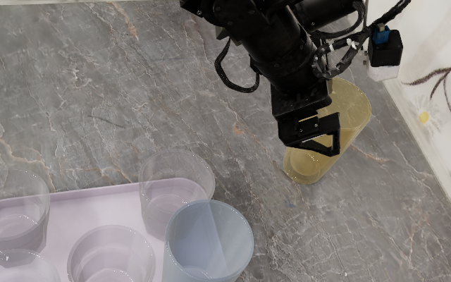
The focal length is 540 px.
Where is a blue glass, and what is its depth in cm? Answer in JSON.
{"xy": [211, 252], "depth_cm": 59.1}
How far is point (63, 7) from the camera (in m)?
0.85
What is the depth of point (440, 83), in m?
0.83
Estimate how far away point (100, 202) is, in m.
0.66
